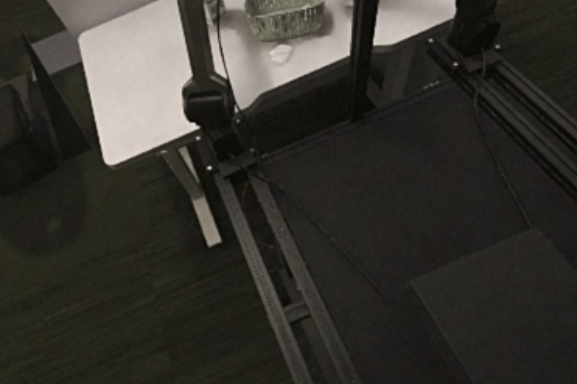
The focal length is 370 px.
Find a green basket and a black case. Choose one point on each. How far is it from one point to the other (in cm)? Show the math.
Green basket: pixel (263, 30), depth ≈ 99.4 cm
Black case: pixel (27, 145), depth ≈ 179.2 cm
Offset in the image plane ≈ 111.6 cm
Depth offset = 179.2 − 99.4 = 79.8 cm
Total distance = √(offset in the image plane² + depth offset²) = √(111.6² + 79.8²) = 137.2 cm
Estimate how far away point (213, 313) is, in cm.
145.3
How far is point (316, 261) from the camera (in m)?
0.725
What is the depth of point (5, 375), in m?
1.500
